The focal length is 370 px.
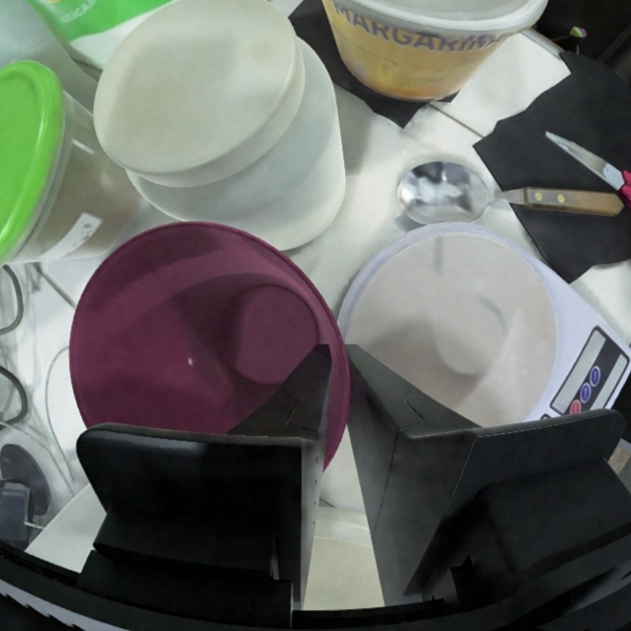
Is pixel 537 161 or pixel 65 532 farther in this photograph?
pixel 537 161

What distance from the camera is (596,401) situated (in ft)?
0.708

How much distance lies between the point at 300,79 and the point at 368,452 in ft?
0.358

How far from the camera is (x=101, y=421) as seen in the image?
0.106 metres

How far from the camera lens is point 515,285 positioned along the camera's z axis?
208mm

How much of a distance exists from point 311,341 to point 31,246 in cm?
17.7

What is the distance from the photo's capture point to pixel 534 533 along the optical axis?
0.032m

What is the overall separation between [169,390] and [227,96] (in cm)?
11.7

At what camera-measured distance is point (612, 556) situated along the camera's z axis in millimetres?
23

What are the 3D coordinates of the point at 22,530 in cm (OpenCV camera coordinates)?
(-31.7, 24.5, 26.1)

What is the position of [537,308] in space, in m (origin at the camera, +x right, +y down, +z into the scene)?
(0.144, -0.003, 0.207)

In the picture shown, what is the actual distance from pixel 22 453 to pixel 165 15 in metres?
0.425

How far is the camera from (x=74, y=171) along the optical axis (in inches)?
6.61

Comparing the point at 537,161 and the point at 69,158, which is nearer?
the point at 69,158

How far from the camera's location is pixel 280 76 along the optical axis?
92mm

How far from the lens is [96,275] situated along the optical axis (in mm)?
95

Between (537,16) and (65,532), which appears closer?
(537,16)
